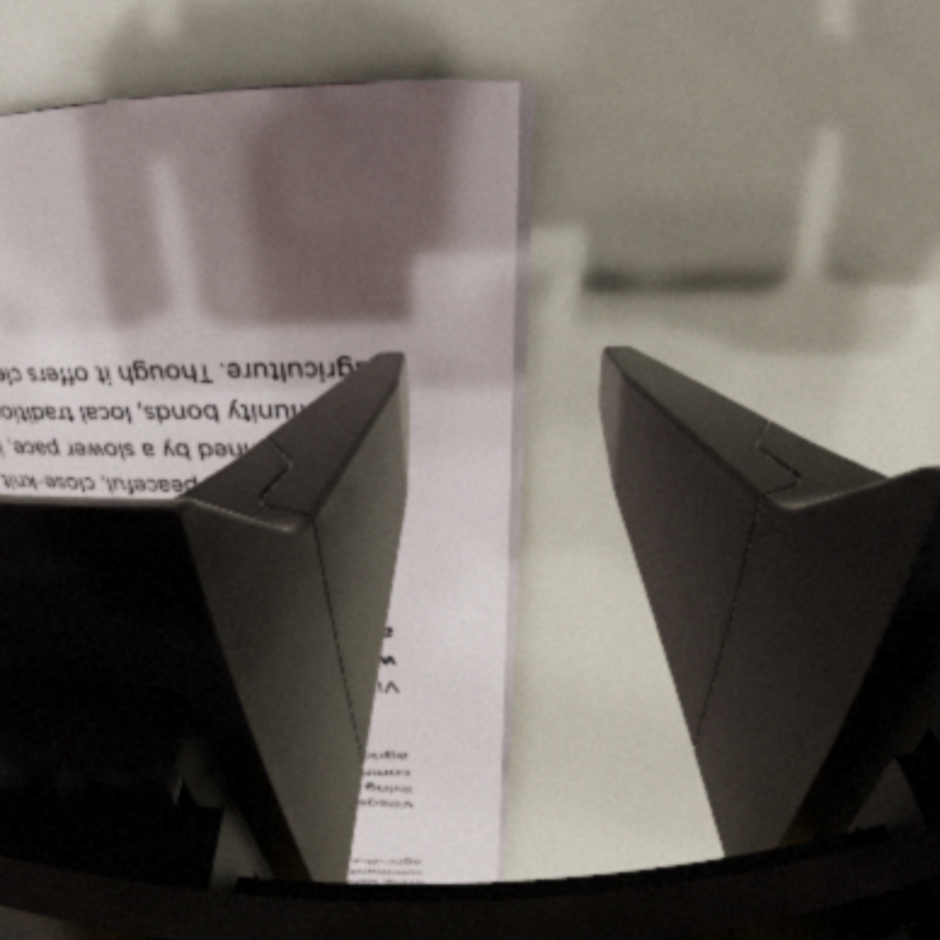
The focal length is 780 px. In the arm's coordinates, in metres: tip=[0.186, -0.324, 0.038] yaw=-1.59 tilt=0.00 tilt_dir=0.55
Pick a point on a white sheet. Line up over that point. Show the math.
White sheet: pixel (524, 253)
Spot straight below the gripper: (497, 332)
Error right in the image ≈ 0.005 m
Error up in the image ≈ 0.013 m
Image right, in the arm's axes = (cos(yaw), sin(yaw)) = (cos(-1.59), sin(-1.59)) = (-0.019, -1.000)
Image up, in the arm's axes = (-sin(yaw), cos(yaw)) = (1.000, -0.019)
Move = error right × image right + error up × image up = 0.005 × (-0.019, -1.000) + 0.013 × (1.000, -0.019) = (0.013, -0.005) m
New position = tip + move = (0.186, -0.324) + (0.013, -0.005) = (0.199, -0.329) m
Distance to move = √(0.013² + (-0.005)²) = 0.014 m
Lined up to begin with (within 0.02 m)? 0.014 < 0.02, so yes
